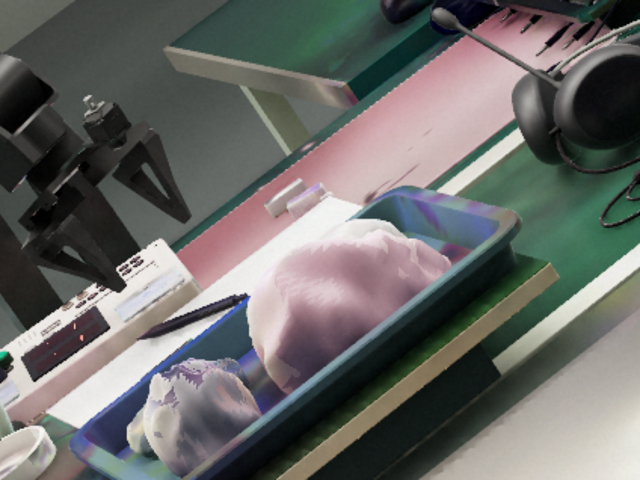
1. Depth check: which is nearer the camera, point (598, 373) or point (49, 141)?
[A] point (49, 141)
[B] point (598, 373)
[B]
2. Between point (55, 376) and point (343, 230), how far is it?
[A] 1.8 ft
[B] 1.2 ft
[B]
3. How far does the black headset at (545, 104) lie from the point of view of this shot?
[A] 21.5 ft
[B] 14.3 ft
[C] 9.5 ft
[C]
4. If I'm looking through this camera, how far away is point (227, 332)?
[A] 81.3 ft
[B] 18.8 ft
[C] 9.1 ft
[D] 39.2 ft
[C]
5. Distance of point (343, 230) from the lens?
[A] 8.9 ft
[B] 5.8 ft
[A]
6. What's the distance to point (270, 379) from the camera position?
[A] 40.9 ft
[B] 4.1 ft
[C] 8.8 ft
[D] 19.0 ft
[C]
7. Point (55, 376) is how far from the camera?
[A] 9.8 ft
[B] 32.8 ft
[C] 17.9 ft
[A]
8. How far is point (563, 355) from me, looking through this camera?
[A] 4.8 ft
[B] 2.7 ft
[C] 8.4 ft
[C]
